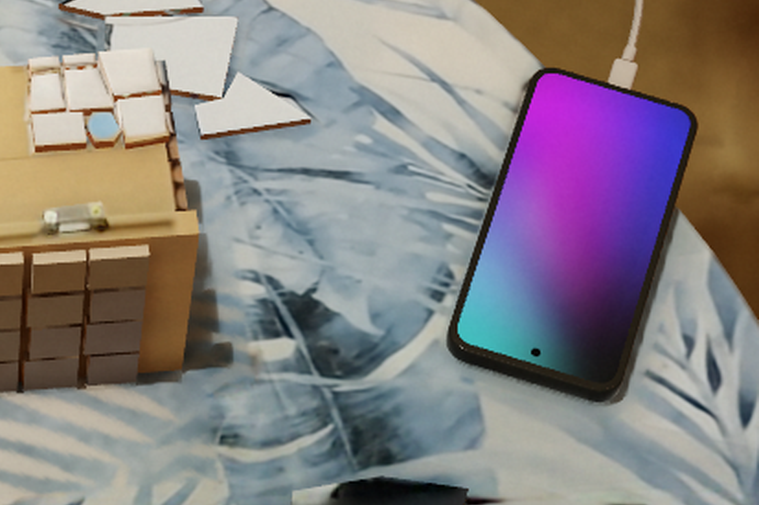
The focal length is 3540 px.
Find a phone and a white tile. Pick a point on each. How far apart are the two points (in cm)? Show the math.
Phone: at (603, 224), depth ≈ 151.9 cm
White tile: at (239, 107), depth ≈ 155.2 cm
Gap in the image plane ≈ 16.3 cm
Depth gap = 155.2 - 151.9 = 3.3 cm
Straight-line distance = sqrt(gap in the image plane^2 + depth gap^2) = sqrt(16.3^2 + 3.3^2) = 16.6 cm
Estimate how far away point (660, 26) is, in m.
2.489
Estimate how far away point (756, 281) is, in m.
2.383
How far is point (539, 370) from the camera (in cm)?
148.1
